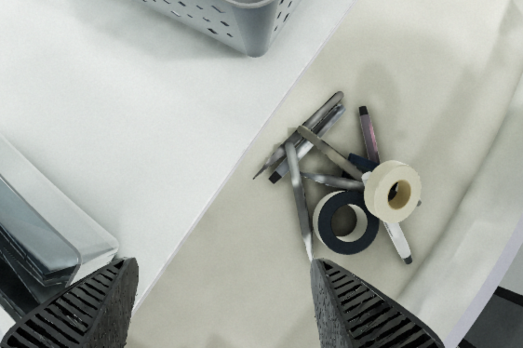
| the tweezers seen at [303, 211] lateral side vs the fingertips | Right |
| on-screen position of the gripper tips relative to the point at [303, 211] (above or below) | Below |
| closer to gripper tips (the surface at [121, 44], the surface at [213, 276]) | The surface at [121, 44] |
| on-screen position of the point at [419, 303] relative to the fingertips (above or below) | Below |
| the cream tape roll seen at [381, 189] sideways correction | Right 109 mm |
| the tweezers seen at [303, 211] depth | 305 mm |
